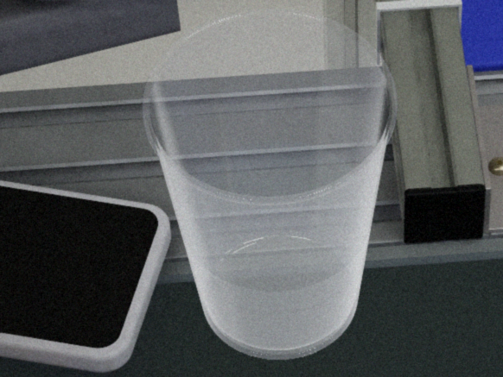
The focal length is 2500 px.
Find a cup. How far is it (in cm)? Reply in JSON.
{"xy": [276, 192], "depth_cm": 89.6}
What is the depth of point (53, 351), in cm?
90.1
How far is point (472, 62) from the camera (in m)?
1.00
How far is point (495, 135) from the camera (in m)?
0.98
